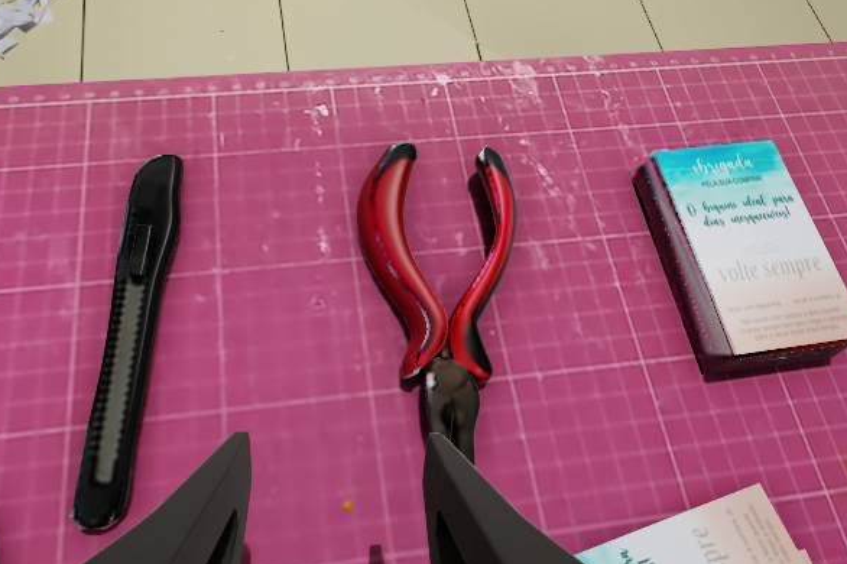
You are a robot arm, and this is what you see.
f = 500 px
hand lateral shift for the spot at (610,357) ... Right by 0.10m
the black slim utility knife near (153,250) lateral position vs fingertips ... Left by 0.07m
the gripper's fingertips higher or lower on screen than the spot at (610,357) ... Lower
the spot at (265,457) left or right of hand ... Left
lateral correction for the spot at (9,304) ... Left
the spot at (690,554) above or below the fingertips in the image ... Below
